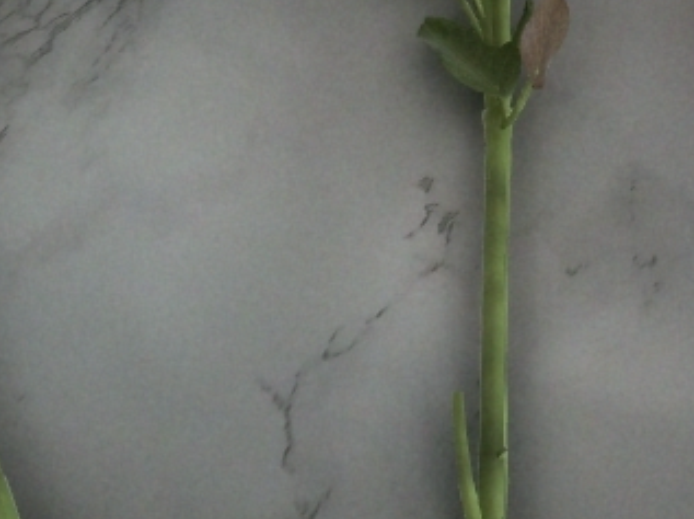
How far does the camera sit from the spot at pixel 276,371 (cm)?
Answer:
about 17 centimetres
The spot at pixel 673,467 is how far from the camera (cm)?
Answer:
about 15 centimetres
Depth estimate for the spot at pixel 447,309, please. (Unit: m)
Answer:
about 0.17 metres
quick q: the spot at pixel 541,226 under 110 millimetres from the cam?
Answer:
no
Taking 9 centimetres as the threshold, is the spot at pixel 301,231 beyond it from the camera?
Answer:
yes
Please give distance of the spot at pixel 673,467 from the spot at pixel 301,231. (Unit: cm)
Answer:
about 9 centimetres
